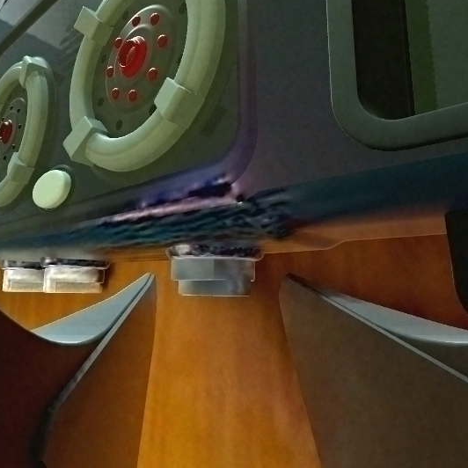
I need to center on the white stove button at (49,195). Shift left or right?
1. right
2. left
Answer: 2. left
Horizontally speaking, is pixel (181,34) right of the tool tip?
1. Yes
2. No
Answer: 2. No
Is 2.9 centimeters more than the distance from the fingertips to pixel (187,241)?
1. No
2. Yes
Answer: 2. Yes
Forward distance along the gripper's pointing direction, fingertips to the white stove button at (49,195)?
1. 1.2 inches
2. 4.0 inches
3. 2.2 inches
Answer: 3. 2.2 inches
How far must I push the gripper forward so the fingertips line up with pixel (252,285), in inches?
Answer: 0.5 inches
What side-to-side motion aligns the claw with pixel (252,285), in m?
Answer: 0.014 meters to the right
